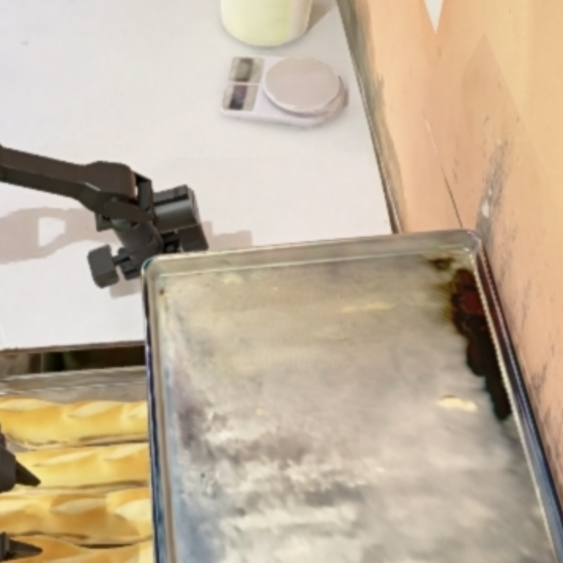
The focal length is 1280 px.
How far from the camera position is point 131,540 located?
1.743 m

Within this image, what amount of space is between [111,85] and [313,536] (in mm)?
1175

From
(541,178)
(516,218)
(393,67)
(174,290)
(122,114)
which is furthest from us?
(122,114)

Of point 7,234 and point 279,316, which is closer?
point 279,316

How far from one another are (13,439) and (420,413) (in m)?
0.628

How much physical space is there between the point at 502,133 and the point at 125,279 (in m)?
0.728

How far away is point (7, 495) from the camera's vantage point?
1743mm

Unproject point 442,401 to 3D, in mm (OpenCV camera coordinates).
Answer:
(198, 148, 1588)

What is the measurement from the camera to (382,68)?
2.237 metres

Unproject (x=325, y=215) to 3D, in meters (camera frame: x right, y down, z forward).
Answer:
(0.075, -0.113, 2.198)

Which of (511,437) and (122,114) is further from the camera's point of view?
(122,114)

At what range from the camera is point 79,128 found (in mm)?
2296

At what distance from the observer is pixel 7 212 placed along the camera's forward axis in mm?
2156

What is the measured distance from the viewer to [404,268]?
5.650 feet

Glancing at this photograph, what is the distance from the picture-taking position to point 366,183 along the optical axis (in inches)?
88.68

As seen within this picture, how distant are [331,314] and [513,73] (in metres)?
0.380

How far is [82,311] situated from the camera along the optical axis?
203.0cm
